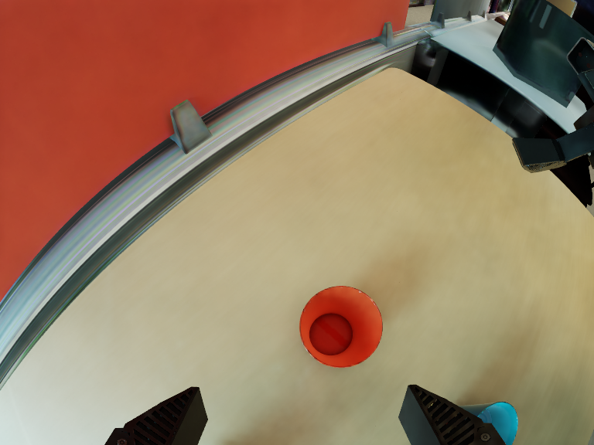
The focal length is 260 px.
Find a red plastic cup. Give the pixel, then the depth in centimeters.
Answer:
(335, 331), 28.9 centimeters

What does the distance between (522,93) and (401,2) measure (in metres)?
0.522

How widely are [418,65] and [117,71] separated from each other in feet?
3.009

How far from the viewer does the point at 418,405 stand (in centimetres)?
9.3

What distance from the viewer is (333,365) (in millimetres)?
200

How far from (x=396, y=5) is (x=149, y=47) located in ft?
2.198

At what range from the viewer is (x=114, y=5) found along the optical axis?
16.1 centimetres

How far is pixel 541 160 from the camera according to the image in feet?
0.522

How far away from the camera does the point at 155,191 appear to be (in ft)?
1.171

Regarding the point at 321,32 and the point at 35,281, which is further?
the point at 321,32

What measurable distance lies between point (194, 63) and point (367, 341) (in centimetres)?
40.8

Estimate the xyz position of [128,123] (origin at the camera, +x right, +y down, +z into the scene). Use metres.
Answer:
(-0.227, -0.133, 0.281)

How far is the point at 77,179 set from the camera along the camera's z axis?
26.2cm

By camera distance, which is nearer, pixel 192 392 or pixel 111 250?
pixel 192 392

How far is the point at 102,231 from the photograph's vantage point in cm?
30.7

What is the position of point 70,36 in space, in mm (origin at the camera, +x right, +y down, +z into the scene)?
(-239, -197, 148)

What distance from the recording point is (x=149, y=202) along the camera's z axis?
1.173ft

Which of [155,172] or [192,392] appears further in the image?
[155,172]
